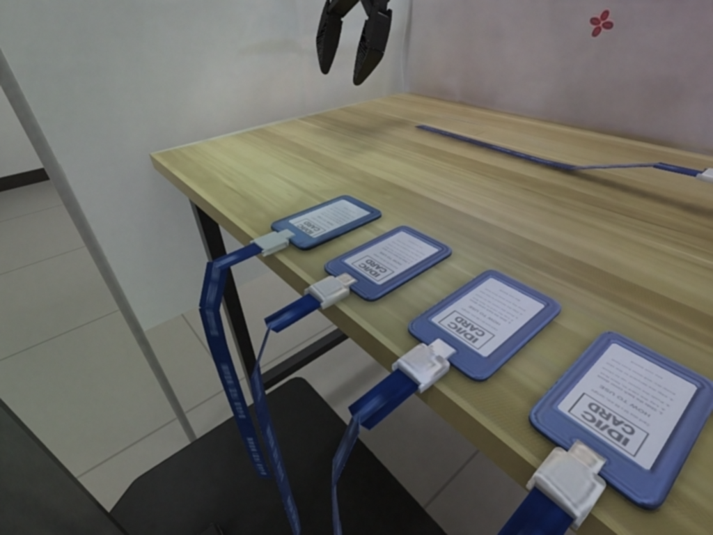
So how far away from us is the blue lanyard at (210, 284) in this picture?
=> 14.3 in.
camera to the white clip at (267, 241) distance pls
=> 15.1 in.
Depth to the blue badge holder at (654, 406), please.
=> 9.0 in.
